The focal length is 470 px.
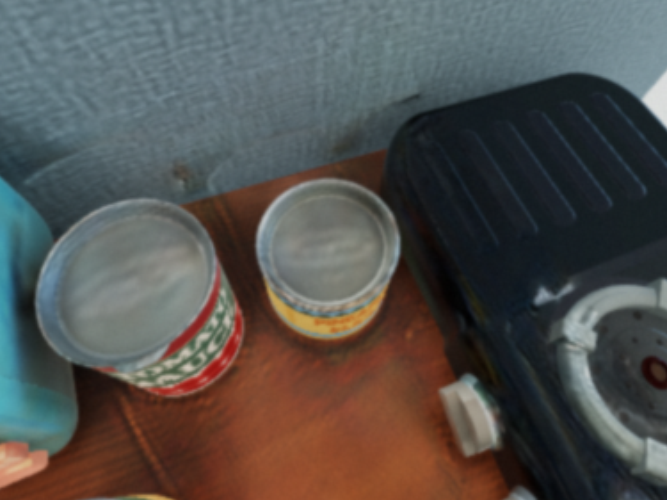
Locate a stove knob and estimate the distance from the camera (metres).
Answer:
[468,419], 0.213 metres

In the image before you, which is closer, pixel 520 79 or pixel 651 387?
pixel 651 387

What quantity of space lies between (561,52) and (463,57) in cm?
8.4

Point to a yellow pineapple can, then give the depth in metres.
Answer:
(340, 228), 0.228 metres

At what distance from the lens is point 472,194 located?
0.24m

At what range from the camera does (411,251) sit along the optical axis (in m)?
0.26

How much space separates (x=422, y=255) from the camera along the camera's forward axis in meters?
0.24

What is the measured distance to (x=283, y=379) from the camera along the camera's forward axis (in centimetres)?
24.5

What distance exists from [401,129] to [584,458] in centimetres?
17.6

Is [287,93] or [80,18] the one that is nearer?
[80,18]

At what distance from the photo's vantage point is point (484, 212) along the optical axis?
0.782ft

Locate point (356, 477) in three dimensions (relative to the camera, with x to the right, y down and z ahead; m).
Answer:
(0.012, 0.101, 0.229)

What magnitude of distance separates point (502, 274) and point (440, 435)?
0.08 meters

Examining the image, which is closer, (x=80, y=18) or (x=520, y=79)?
(x=80, y=18)

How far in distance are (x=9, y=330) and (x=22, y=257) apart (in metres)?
0.04

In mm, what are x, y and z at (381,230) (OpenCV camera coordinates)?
(24, -11, 227)

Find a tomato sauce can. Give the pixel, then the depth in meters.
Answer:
(162, 299), 0.183 meters

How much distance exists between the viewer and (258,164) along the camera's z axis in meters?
0.29

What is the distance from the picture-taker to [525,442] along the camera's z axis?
0.657 ft

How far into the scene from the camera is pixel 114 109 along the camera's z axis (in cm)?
21.1
